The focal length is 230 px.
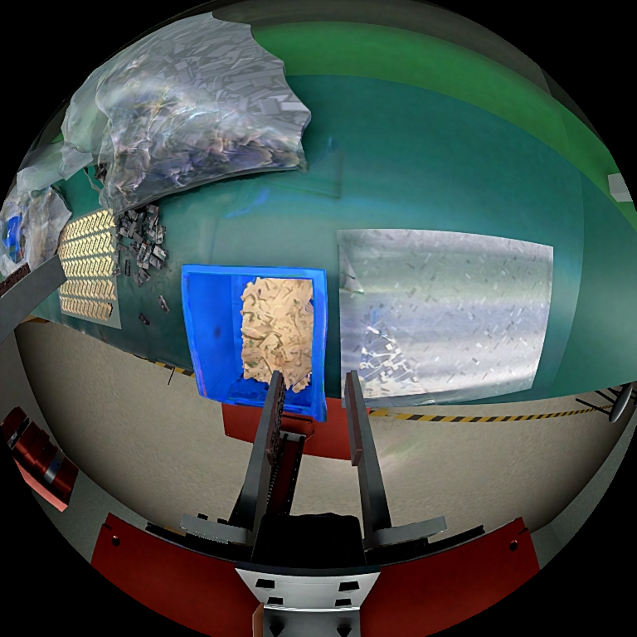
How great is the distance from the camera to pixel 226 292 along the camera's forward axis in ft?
0.664

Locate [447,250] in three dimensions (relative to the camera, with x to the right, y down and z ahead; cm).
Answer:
(11.7, -6.2, 18.1)

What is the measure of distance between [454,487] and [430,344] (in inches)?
72.74

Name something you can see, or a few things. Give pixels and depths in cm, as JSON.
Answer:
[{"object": "blue plastic bin", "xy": [223, 384], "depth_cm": 20.8}, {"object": "tan crumpled material", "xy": [279, 333], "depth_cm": 20.9}]

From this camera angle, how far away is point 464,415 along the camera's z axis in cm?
103.0

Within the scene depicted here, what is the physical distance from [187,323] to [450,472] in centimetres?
177.0

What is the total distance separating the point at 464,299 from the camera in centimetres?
19.0

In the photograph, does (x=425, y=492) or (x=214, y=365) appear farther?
(x=425, y=492)

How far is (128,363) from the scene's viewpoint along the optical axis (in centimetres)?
116.2

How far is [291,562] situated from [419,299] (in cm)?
20.4

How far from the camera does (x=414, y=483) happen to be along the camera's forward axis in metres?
1.203

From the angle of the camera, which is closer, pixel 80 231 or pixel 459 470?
pixel 80 231

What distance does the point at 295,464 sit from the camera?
0.620 metres

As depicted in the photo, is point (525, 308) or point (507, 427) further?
point (507, 427)

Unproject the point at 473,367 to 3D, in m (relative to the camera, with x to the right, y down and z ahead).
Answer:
(0.166, 0.053, 0.207)

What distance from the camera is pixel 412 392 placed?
0.723 feet

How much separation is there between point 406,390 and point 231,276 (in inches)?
8.24

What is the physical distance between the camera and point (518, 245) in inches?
6.80
